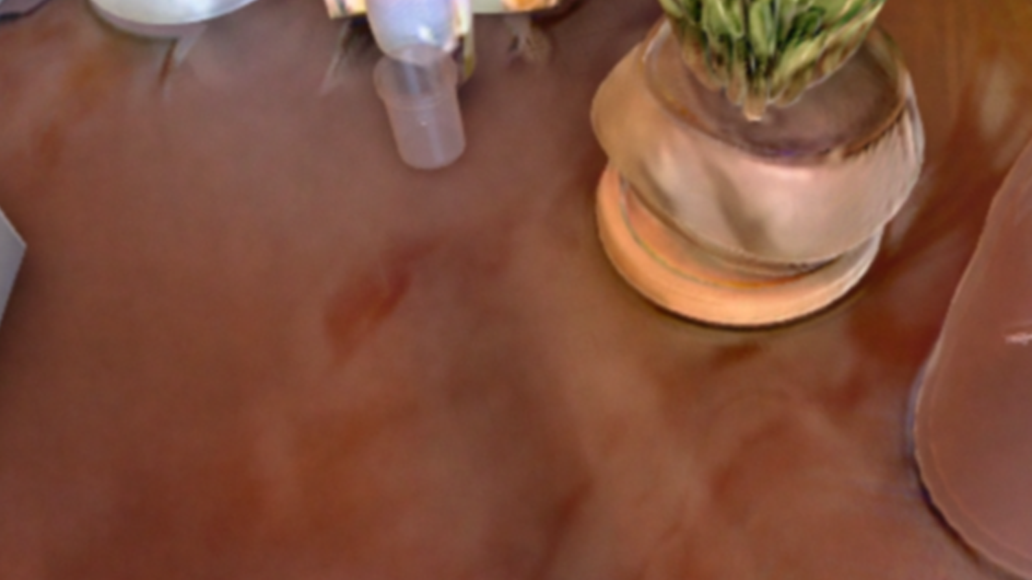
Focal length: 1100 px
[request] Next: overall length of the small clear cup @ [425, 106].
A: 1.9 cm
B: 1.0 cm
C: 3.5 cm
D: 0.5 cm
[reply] C
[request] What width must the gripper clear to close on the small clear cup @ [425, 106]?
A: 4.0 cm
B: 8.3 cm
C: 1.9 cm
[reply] C
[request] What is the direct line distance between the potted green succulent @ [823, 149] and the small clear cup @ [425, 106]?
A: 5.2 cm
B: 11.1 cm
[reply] B
